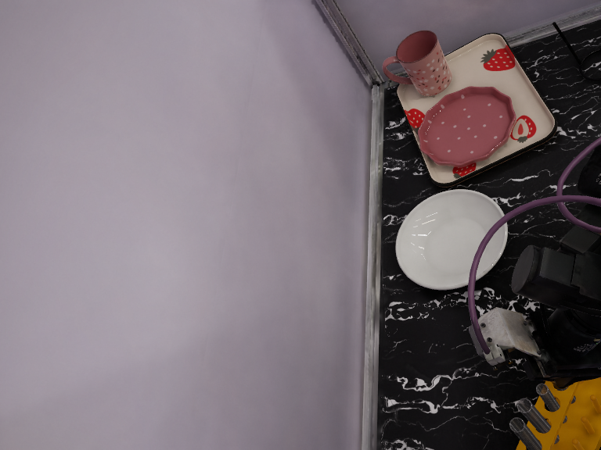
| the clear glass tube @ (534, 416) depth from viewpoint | 775 mm |
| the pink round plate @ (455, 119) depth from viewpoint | 1285 mm |
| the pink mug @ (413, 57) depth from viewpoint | 1358 mm |
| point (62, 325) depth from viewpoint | 580 mm |
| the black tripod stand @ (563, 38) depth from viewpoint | 1153 mm |
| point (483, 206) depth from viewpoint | 1125 mm |
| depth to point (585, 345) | 688 mm |
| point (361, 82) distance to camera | 1536 mm |
